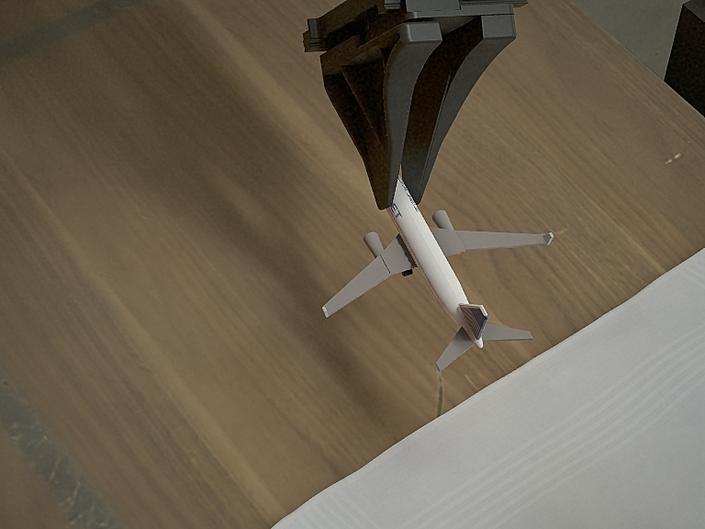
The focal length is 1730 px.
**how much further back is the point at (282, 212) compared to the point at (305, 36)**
145 millimeters

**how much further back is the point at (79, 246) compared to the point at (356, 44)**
153 millimeters

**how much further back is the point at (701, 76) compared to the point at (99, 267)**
188 millimeters

